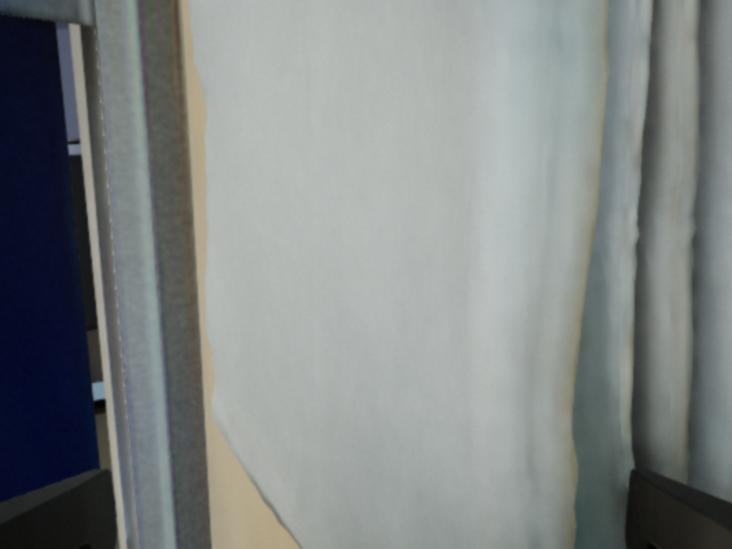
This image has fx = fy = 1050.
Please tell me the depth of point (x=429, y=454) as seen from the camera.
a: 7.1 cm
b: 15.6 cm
b
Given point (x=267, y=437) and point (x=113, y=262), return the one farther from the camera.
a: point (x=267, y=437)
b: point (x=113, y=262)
b
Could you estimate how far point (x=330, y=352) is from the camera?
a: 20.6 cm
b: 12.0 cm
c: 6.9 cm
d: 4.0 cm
a
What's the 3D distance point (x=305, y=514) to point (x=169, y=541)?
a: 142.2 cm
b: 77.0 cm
b
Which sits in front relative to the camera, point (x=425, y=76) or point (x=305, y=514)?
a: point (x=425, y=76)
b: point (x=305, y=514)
a
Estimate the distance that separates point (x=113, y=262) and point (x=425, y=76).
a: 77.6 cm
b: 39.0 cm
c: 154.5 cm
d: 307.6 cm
a
